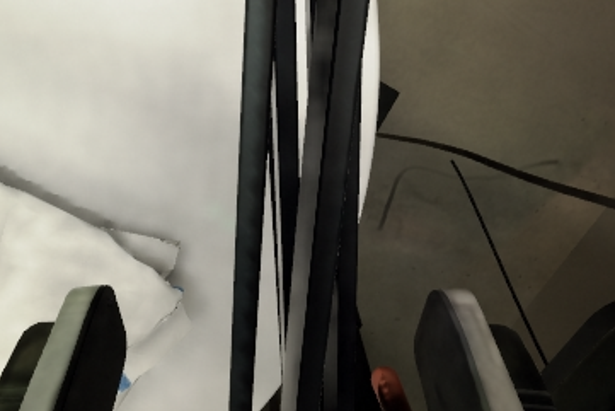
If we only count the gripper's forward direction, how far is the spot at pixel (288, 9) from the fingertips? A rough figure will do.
3 centimetres
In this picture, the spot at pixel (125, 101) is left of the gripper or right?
left
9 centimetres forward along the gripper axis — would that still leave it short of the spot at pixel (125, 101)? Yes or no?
yes
